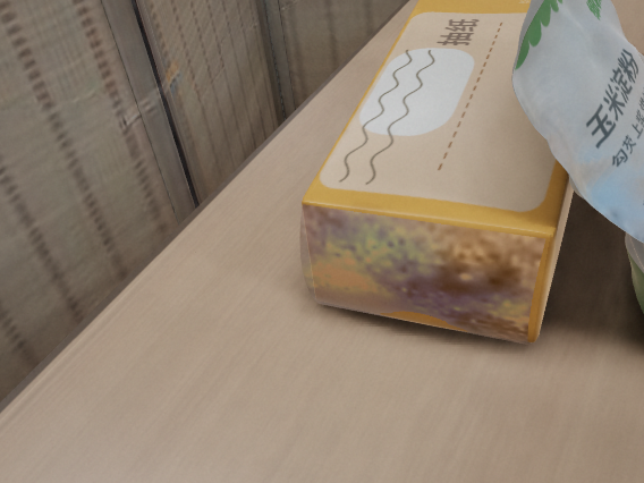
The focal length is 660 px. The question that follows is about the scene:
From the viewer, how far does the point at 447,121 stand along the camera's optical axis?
0.352m

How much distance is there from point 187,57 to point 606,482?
63.3 cm

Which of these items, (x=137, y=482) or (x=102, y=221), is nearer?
(x=137, y=482)

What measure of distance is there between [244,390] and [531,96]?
0.629 ft

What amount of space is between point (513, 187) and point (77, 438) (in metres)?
0.241

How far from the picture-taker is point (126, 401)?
1.099 ft

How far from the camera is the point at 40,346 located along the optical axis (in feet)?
2.209

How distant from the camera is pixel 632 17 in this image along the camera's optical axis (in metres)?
0.579

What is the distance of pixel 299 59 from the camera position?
3.818ft

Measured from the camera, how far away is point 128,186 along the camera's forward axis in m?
0.685

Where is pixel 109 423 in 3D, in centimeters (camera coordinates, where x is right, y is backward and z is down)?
(-10.6, -32.6, 9.1)

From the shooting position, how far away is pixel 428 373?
329 mm

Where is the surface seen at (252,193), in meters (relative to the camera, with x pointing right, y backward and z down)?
(-0.048, -0.454, -0.033)

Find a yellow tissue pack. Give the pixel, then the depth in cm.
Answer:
(467, 178), 31.6 cm

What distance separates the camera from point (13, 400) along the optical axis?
34.3 centimetres

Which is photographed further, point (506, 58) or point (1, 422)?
point (506, 58)

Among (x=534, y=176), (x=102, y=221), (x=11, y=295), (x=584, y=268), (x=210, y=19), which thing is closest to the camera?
(x=534, y=176)

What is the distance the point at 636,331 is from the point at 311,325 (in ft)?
0.539
